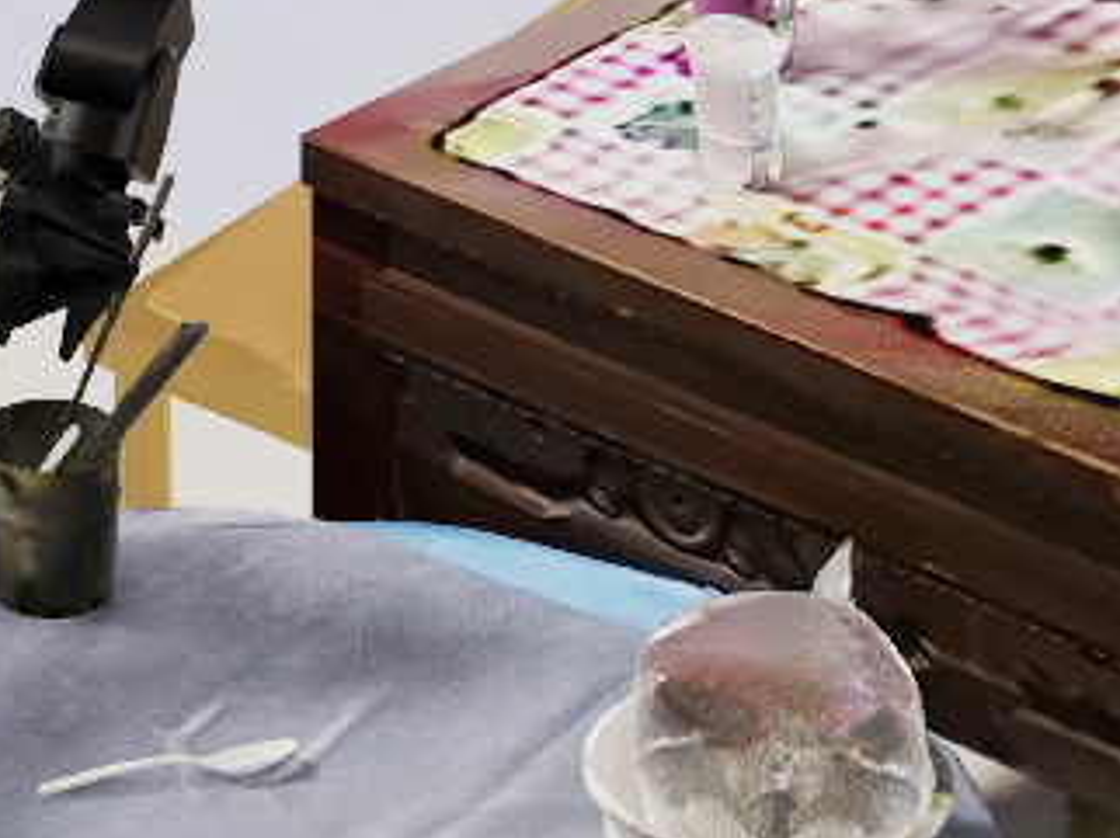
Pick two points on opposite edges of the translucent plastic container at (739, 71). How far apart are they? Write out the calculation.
Actual span: about 10.0 cm
Opposite edges: (733, 18), (733, 186)
Span in pixels = 186 - 18 = 168 px
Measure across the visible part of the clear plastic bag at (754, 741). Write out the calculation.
Actual span: about 15.6 cm
Opposite edges: (643, 789), (910, 676)
Span in pixels = sqrt((910 - 643)^2 + (789 - 676)^2) = 290 px
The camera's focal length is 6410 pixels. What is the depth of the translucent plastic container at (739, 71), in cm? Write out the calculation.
Depth = focal length * actual span / span in pixels = 6410 * 10.0 / 168 = 381.5 cm
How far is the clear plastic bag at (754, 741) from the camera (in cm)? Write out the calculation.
Depth = focal length * actual span / span in pixels = 6410 * 15.6 / 290 = 344.8 cm
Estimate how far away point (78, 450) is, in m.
3.80
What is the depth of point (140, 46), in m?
3.87
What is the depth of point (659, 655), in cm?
344.1
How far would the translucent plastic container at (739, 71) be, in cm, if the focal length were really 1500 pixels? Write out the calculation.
Depth = focal length * actual span / span in pixels = 1500 * 10.0 / 168 = 89.3 cm
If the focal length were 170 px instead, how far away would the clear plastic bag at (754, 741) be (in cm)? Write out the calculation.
Depth = focal length * actual span / span in pixels = 170 * 15.6 / 290 = 9.1 cm
